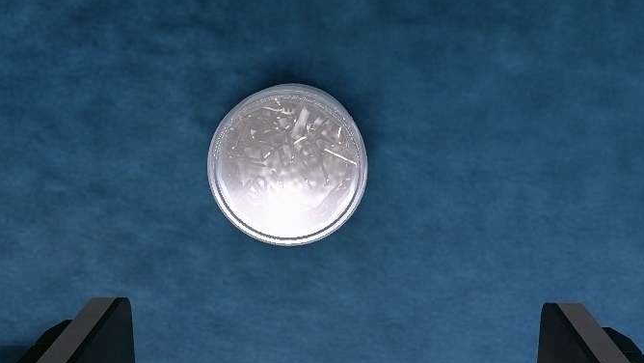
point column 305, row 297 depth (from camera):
31 cm
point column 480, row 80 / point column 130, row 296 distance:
17 cm
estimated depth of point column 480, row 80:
28 cm
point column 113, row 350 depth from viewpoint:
14 cm
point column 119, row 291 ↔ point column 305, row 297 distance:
8 cm
